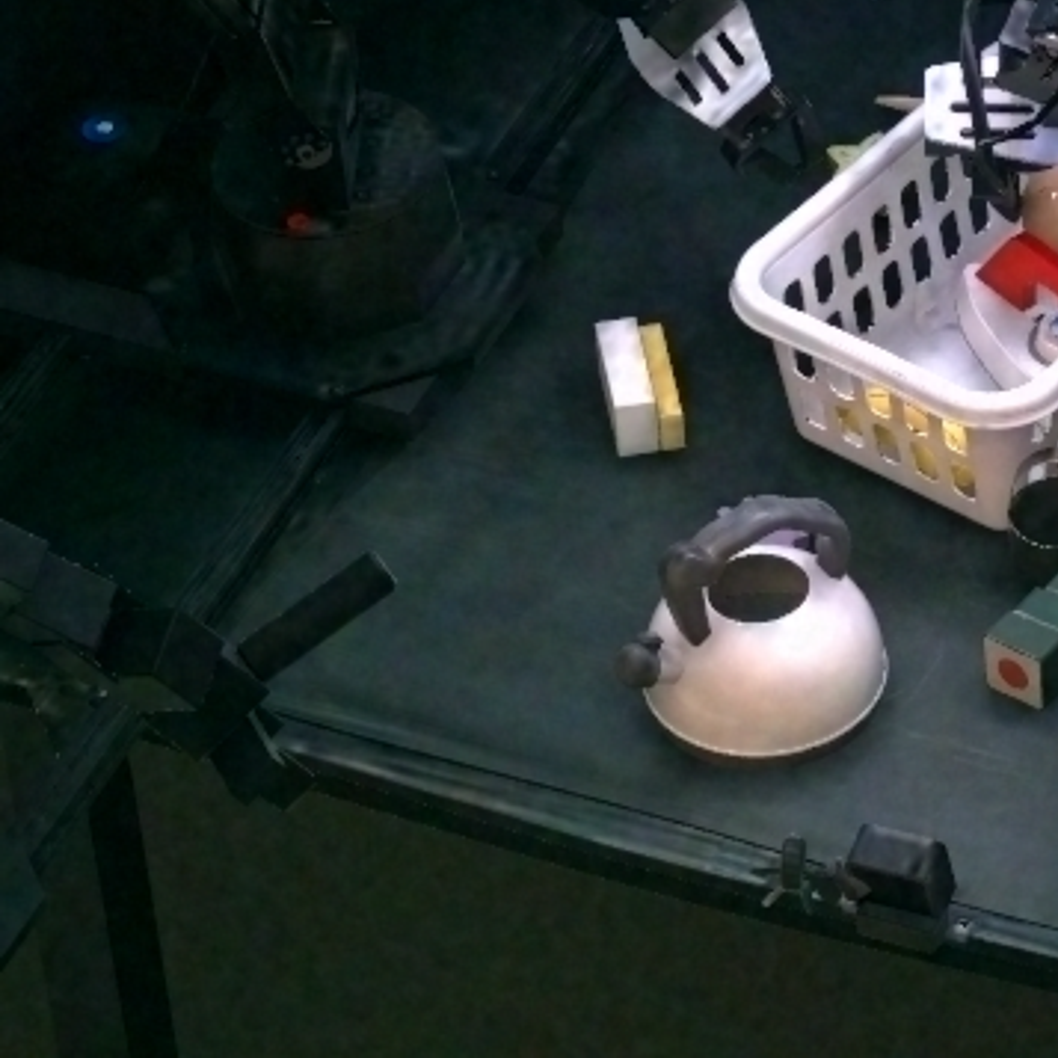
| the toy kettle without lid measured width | 0.14 meters. |
